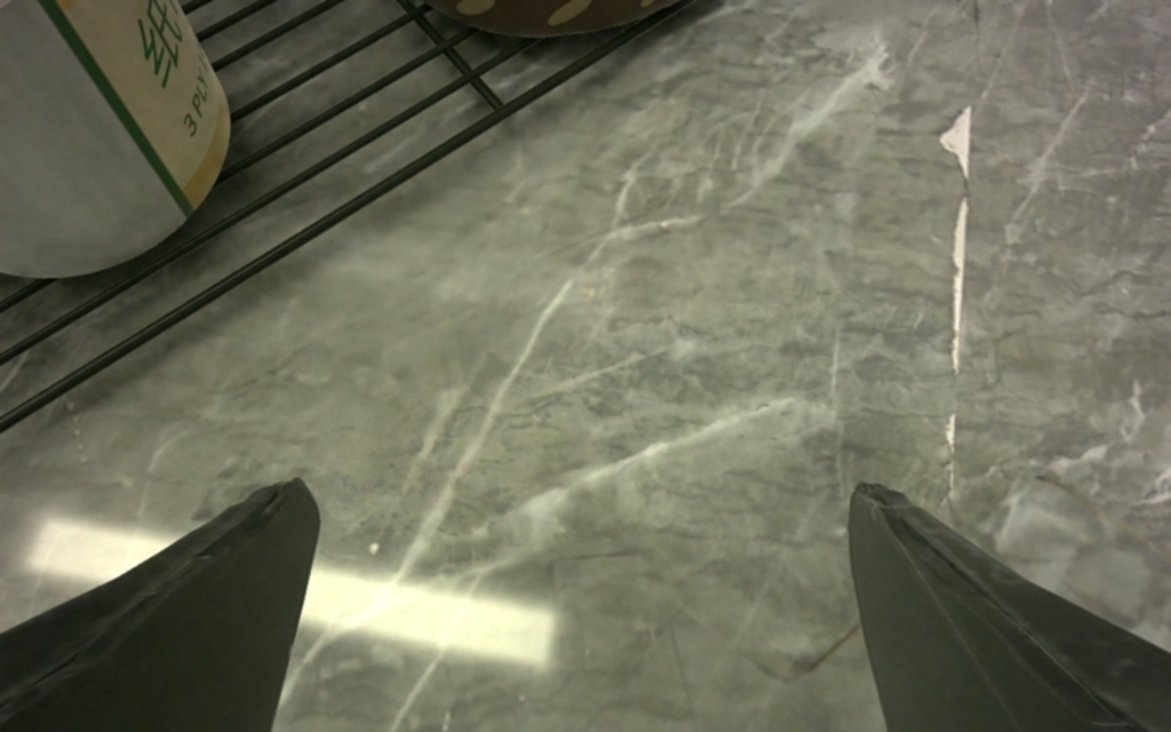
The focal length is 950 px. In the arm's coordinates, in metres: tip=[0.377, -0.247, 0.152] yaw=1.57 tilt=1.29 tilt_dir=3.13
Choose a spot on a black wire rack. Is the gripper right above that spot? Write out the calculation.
Black wire rack: pixel (368, 40)
Where the gripper would land: (573, 610)
Error right in the picture ≈ -0.067 m
Error up in the picture ≈ 0.184 m
Picture right, in the arm's axes = (cos(yaw), sin(yaw)) = (cos(1.57), sin(1.57)) = (0.001, 1.000)
Picture up, in the arm's axes = (-sin(yaw), cos(yaw)) = (-1.000, 0.001)
Move = error right * picture right + error up * picture up = -0.067 * (0.001, 1.000) + 0.184 * (-1.000, 0.001) = (-0.184, -0.067) m
New position = tip + move = (0.377, -0.247) + (-0.184, -0.067) = (0.193, -0.314) m
Length of the move = sqrt((-0.184)^2 + (-0.067)^2) = 0.196 m
Lined up (within 0.02 m)? 0.196 >= 0.02, so no
